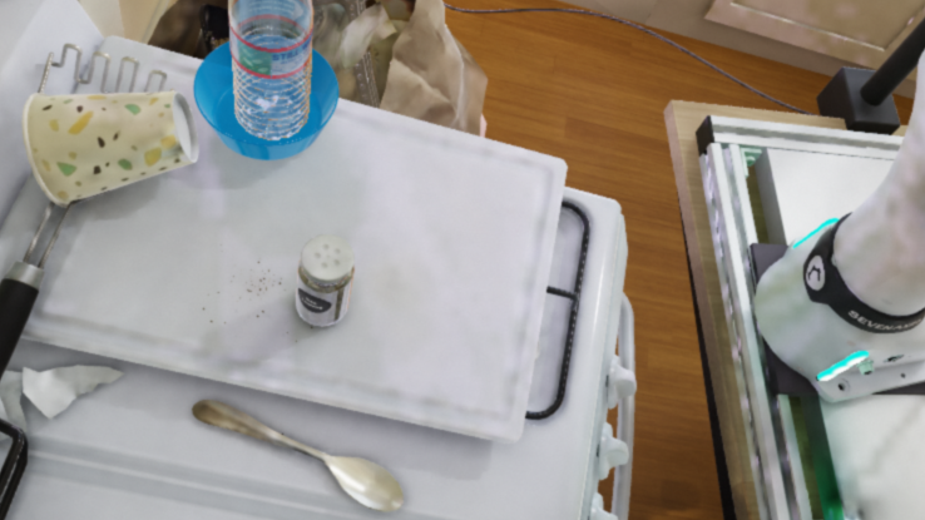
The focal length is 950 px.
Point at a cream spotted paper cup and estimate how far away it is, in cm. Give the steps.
Pixel: (112, 133)
Endpoints: (109, 94), (110, 190)
Size in pixels = √((110 − 109)² + (190 − 94)²) = 96 px
Real size ≈ 7.6 cm
Depth = focal length × real size ÷ size in pixels = 950 × 7.6 ÷ 96 = 75.2 cm
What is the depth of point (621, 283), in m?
1.023
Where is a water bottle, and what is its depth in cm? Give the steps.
Pixel: (273, 72)
Endpoints: (232, 55), (312, 55)
Size in pixels = 312 − 232 = 80 px
Real size ≈ 6.1 cm
Depth = focal length × real size ÷ size in pixels = 950 × 6.1 ÷ 80 = 72.4 cm
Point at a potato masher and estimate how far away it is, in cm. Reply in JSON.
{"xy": [9, 325], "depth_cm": 69.4}
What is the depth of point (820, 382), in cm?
97.5
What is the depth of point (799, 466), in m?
0.940
